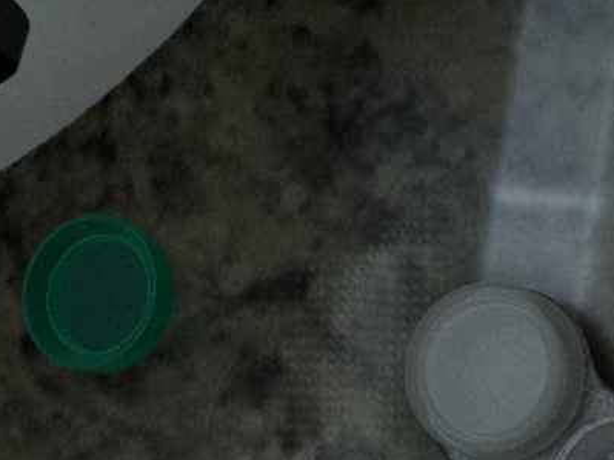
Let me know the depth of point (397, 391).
15.1 in.

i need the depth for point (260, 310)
15.7 in.

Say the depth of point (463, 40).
15.4 in.

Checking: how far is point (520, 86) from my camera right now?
15.1 in.

